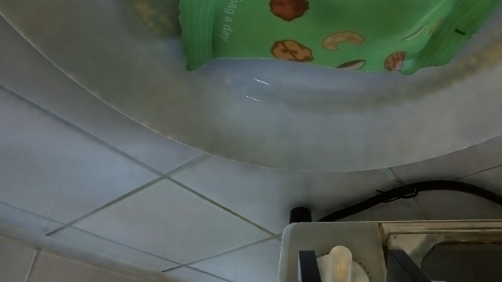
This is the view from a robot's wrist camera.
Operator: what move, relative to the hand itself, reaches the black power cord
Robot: right: 47 millimetres / up: 22 millimetres / forward: 67 millimetres
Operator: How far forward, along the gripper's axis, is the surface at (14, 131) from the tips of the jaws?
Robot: approx. 35 millimetres
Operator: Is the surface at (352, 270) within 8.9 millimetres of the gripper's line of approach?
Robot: no
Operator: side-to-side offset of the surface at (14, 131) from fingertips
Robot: left: 165 millimetres
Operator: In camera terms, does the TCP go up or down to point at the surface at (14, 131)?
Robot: up
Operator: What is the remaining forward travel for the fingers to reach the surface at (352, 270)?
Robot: approx. 35 millimetres
